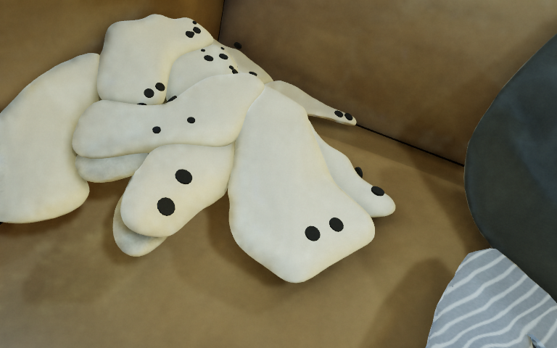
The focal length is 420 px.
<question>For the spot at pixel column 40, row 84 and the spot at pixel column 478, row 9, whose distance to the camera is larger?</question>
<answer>the spot at pixel column 478, row 9</answer>
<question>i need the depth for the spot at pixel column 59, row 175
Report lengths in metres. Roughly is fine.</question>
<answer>0.27 m</answer>
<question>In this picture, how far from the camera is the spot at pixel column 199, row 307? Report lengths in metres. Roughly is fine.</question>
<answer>0.25 m</answer>
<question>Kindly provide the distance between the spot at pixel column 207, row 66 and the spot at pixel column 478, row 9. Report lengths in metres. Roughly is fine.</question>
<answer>0.24 m</answer>
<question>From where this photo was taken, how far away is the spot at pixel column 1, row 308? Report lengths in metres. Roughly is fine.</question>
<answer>0.25 m</answer>
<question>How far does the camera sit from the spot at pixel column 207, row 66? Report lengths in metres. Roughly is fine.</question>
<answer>0.35 m</answer>
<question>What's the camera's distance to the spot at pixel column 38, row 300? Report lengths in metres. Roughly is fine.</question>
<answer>0.25 m</answer>
